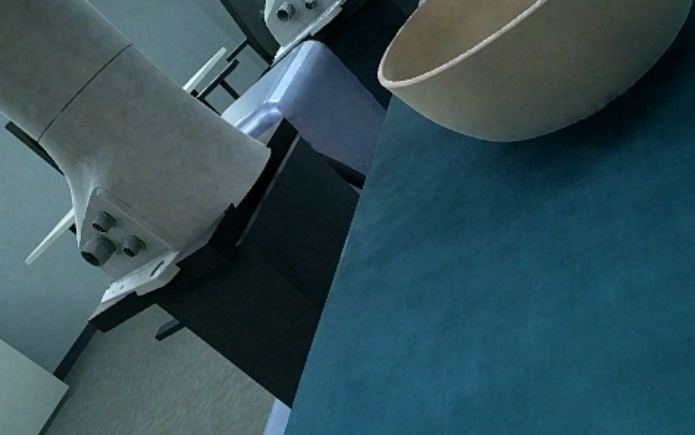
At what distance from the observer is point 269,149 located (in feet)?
1.638

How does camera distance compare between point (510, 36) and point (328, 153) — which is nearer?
point (510, 36)

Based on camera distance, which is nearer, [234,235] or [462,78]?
[462,78]

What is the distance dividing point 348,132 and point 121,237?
0.295m

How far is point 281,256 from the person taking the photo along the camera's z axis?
0.447 meters

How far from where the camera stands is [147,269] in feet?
1.578

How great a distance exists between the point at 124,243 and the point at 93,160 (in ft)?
0.266

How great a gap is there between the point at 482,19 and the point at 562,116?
9.4 centimetres

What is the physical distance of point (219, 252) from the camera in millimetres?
418

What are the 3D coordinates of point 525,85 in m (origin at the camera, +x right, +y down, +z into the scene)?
(0.054, -0.040, 0.182)

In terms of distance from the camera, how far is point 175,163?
0.436 meters

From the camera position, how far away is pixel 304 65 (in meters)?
0.672

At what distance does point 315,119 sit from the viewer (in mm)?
627

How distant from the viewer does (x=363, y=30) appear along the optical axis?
829 millimetres

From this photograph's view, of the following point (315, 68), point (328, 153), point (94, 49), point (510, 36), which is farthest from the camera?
point (315, 68)

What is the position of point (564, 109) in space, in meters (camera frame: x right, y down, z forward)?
(0.070, -0.035, 0.192)

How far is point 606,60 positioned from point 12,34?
1.249 ft
